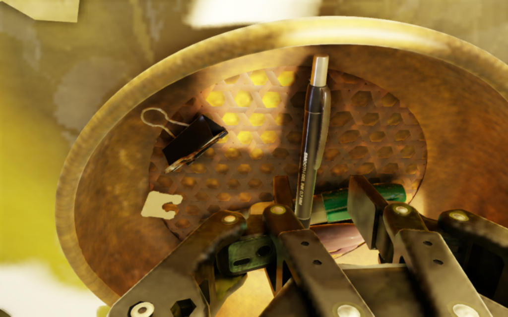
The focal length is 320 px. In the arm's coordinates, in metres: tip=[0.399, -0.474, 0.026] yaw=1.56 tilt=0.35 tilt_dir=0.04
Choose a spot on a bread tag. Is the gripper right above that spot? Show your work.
Bread tag: pixel (151, 209)
Where the gripper would land: (313, 177)
Offset right in the image ≈ -0.102 m
Offset up in the image ≈ -0.040 m
Image right, in the arm's axes = (cos(yaw), sin(yaw)) = (cos(1.56), sin(1.56)) = (0.011, 1.000)
Image up, in the arm's axes = (-sin(yaw), cos(yaw)) = (-1.000, 0.011)
Move = offset right × image right + offset up × image up = -0.102 × (0.011, 1.000) + (-0.040) × (-1.000, 0.011) = (0.039, -0.102) m
Target = tip + move = (0.399, -0.474) + (0.039, -0.102) = (0.438, -0.576) m
Length of the move = √(0.039² + (-0.102)²) = 0.109 m
Lined up (within 0.02 m)? 0.109 ≥ 0.02, so no
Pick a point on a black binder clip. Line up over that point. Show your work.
Black binder clip: pixel (192, 143)
Where the gripper would land: (313, 177)
Offset right in the image ≈ -0.065 m
Offset up in the image ≈ 0.019 m
Image right, in the arm's axes = (cos(yaw), sin(yaw)) = (cos(1.56), sin(1.56)) = (0.011, 1.000)
Image up, in the arm's axes = (-sin(yaw), cos(yaw)) = (-1.000, 0.011)
Move = offset right × image right + offset up × image up = -0.065 × (0.011, 1.000) + 0.019 × (-1.000, 0.011) = (-0.020, -0.065) m
Target = tip + move = (0.399, -0.474) + (-0.020, -0.065) = (0.379, -0.539) m
Length of the move = √((-0.020)² + (-0.065)²) = 0.068 m
Already lined up (within 0.02 m)? 0.068 ≥ 0.02, so no
